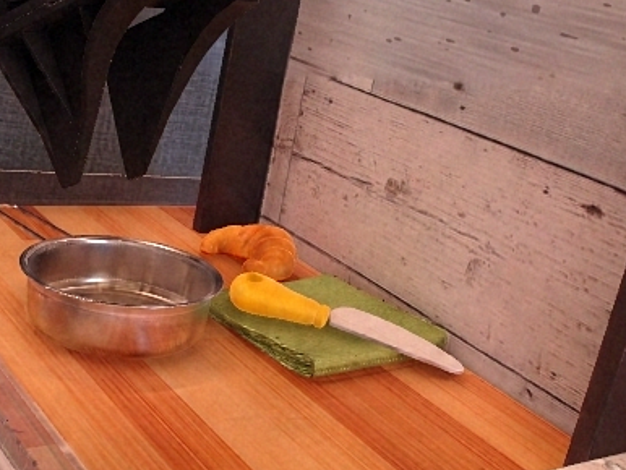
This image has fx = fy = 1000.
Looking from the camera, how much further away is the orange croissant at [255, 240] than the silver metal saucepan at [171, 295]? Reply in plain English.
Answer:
Looks like 8.0 cm.
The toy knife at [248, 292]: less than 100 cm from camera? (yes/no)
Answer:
Yes.
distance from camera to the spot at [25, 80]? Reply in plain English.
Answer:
50.2 cm.
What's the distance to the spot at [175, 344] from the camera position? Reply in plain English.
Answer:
Looks like 47.0 cm.
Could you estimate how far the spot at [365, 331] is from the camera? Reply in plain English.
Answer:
51.8 cm.
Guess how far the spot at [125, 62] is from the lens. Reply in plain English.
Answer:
About 54.1 cm.
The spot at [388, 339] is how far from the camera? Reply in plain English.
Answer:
That's 51.7 cm.
